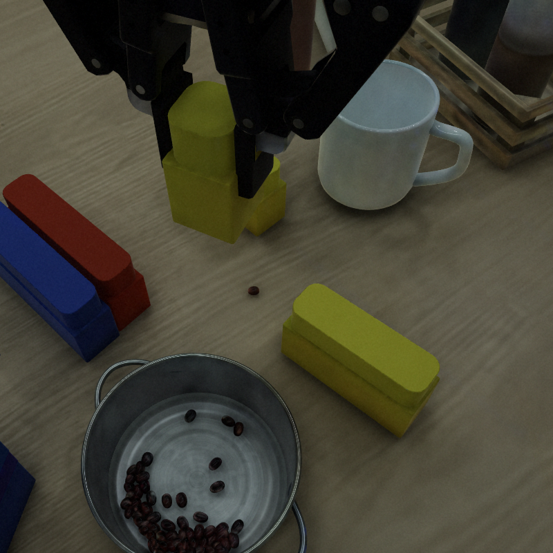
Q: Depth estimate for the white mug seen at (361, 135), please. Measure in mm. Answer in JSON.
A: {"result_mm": 423}
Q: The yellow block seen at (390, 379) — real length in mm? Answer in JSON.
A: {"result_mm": 95}
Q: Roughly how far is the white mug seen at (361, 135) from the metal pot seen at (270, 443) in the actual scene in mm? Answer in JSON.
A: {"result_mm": 213}
